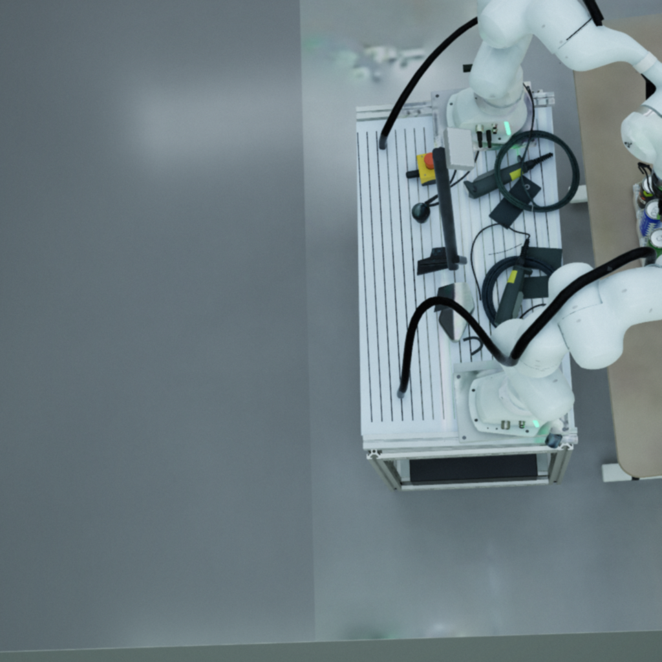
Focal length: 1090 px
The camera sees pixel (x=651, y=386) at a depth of 2.66 m.
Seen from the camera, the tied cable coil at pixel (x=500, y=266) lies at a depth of 2.95 m.
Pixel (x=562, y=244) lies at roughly 3.73 m from the camera.
